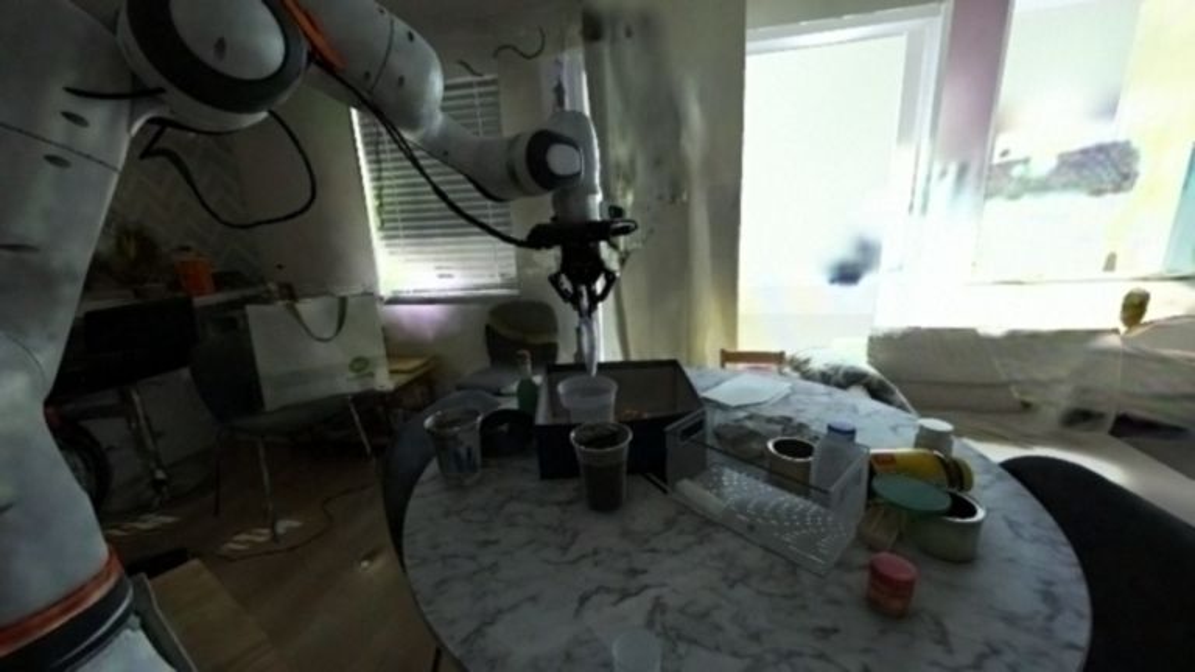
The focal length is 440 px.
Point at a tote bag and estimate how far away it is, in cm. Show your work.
Pixel: (325, 352)
Endpoints: (310, 298), (327, 400)
Apparent span = sqrt((327 - 310)^2 + (400 - 298)^2) = 103 px
Real span ≈ 46.1 cm
Distance from the camera = focal length * real span / apparent span = 440 * 46.1 / 103 = 196.9 cm
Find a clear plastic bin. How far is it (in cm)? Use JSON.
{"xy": [739, 465], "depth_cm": 61.2}
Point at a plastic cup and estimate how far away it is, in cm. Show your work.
Pixel: (599, 437)
Endpoints: (600, 421), (600, 512)
Apparent span = 512 - 421 = 91 px
Real span ≈ 14.2 cm
Distance from the camera = focal length * real span / apparent span = 440 * 14.2 / 91 = 68.7 cm
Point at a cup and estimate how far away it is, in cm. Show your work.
Pixel: (462, 445)
Endpoints: (453, 409), (453, 488)
Apparent span = 488 - 409 = 79 px
Real span ≈ 14.1 cm
Distance from the camera = focal length * real span / apparent span = 440 * 14.1 / 79 = 78.5 cm
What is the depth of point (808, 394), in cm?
111.2
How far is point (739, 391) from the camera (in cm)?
112.5
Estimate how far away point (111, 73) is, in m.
0.337
